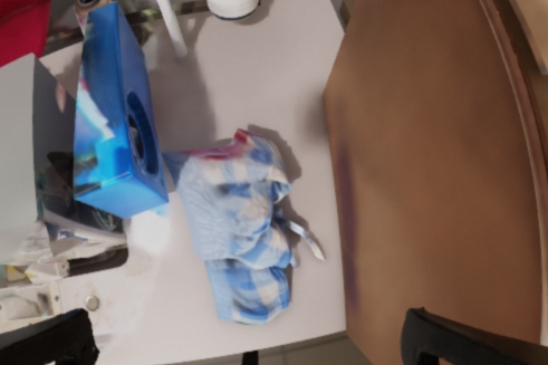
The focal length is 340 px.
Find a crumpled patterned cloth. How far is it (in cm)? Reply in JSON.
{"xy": [221, 199], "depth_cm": 36.1}
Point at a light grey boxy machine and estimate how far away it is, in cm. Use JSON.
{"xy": [78, 170], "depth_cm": 27.6}
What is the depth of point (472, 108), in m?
0.133
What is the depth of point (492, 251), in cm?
12.9
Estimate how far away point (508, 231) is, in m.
0.116
